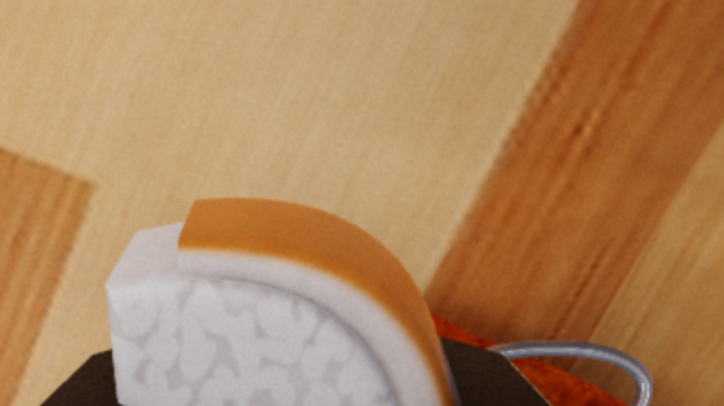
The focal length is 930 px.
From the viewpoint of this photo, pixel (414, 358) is 9.3 centimeters away.
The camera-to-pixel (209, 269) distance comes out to 9.1 centimeters.
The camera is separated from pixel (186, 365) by 9.3 centimeters.
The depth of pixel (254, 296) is 9.1 centimeters.
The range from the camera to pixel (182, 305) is 9.1 centimeters.
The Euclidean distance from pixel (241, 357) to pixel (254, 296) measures 0.7 centimeters.
